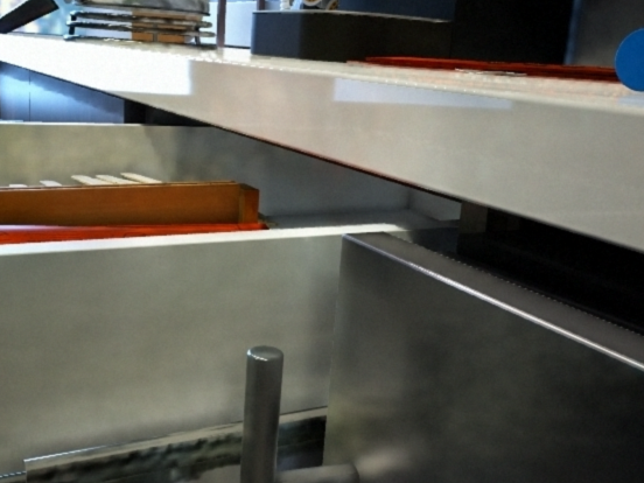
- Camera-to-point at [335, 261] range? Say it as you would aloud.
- three hundred twenty-four millimetres
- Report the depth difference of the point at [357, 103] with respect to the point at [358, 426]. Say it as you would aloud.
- seventy-two millimetres
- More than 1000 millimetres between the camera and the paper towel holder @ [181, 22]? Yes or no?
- no
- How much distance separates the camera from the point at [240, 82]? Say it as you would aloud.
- four hundred forty-four millimetres
